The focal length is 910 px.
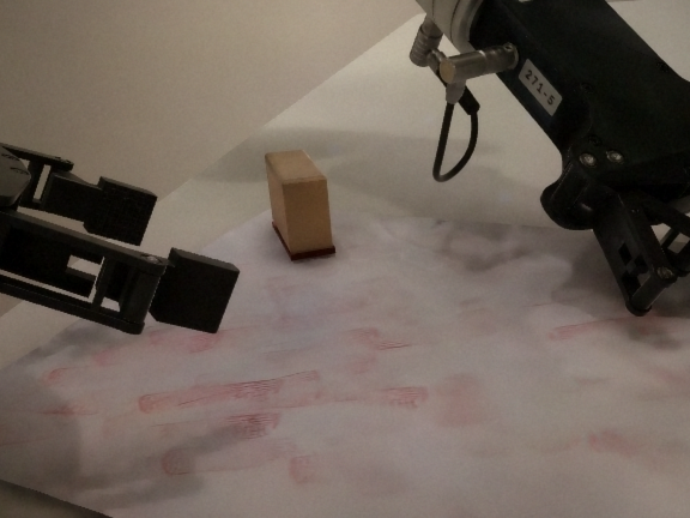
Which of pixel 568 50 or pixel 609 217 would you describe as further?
pixel 568 50

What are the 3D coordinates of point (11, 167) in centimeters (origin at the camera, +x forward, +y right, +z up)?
(23.7, -8.7, 2.4)

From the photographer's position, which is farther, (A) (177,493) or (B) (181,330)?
(B) (181,330)

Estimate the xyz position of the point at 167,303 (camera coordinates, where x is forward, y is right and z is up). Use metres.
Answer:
(0.229, -0.045, -0.011)

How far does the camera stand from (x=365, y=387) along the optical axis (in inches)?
10.47

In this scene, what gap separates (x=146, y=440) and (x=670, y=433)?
0.139 meters

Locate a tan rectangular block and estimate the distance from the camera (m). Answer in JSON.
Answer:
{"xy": [297, 194], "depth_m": 0.352}

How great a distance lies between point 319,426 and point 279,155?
0.163 meters

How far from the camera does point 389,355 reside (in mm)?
283

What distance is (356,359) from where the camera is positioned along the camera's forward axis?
0.928 feet

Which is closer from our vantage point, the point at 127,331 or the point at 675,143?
the point at 127,331

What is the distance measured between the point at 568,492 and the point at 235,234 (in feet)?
0.716

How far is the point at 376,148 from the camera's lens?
0.510 meters

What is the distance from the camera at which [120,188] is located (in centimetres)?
29.4

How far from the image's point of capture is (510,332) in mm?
288

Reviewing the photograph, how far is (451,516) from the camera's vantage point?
0.687 feet

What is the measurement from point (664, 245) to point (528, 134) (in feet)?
0.752

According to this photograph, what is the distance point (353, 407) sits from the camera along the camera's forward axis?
257 mm
